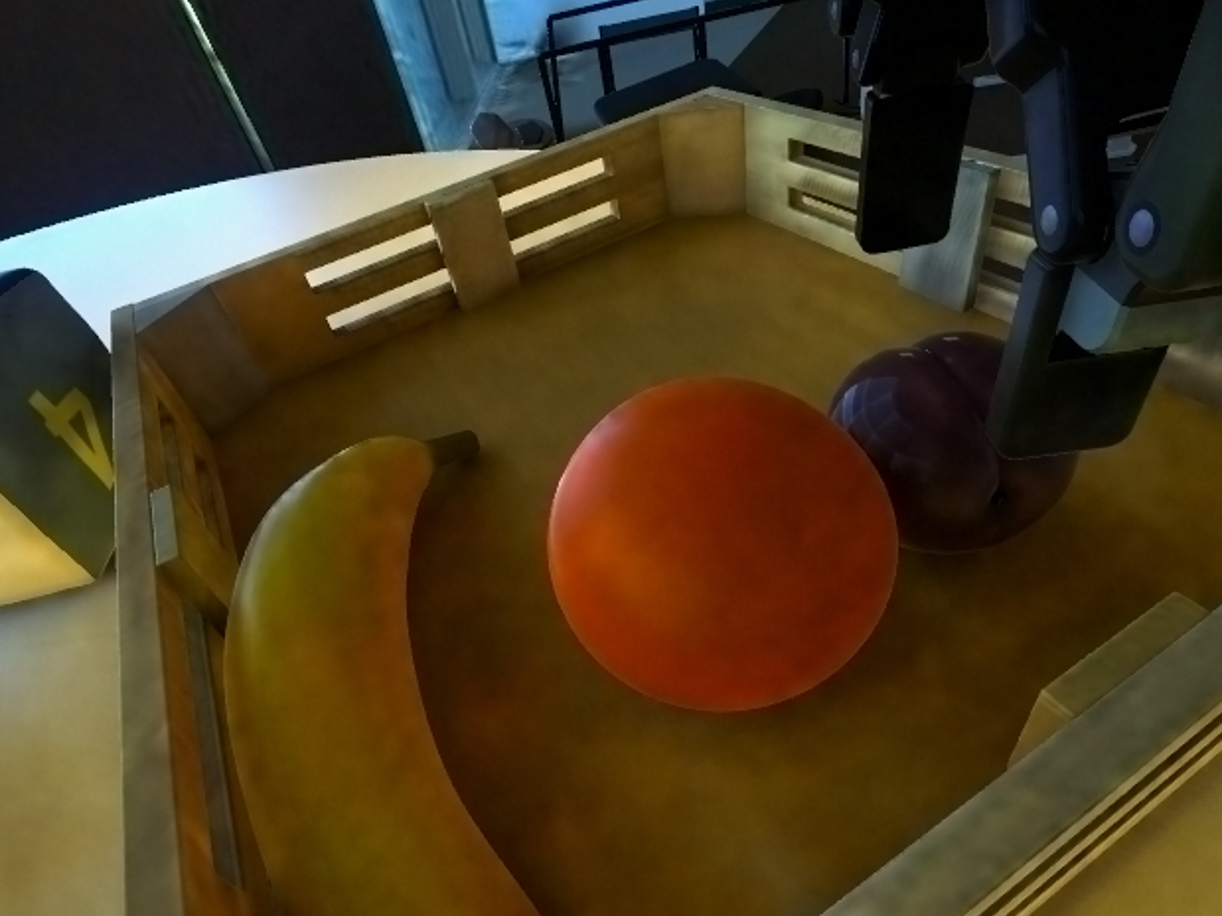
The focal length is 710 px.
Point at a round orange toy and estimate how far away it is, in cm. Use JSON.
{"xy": [691, 522], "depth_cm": 12.3}
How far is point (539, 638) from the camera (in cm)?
18.5
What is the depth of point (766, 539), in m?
0.121
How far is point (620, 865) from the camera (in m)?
0.141
